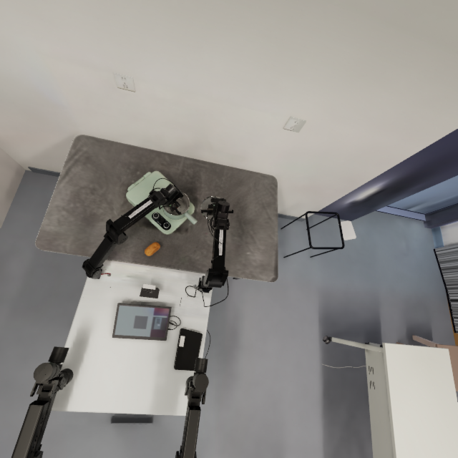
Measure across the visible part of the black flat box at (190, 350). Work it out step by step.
Physical span: about 12.3 cm
Opposite edges: (176, 348), (199, 352)
Span in the image = sqrt((199 - 176)^2 + (352 - 348)^2) = 23 px
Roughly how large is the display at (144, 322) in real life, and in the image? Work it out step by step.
Physical span: about 27.1 cm
Opposite edges: (115, 320), (168, 324)
Span in the image = sqrt((168 - 115)^2 + (324 - 320)^2) = 53 px
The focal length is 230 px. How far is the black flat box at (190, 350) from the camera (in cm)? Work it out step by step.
Distance = focal length * physical span / span in the image = 230 * 12.3 / 23 = 123.0 cm
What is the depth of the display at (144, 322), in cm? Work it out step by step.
Distance = focal length * physical span / span in the image = 230 * 27.1 / 53 = 117.6 cm
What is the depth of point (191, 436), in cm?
96.0
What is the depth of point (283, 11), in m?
0.783
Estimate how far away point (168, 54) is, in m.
0.959
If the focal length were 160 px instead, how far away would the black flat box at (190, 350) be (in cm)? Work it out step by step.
Distance = focal length * physical span / span in the image = 160 * 12.3 / 23 = 85.6 cm
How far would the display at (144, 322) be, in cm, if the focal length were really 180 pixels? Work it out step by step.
Distance = focal length * physical span / span in the image = 180 * 27.1 / 53 = 92.0 cm
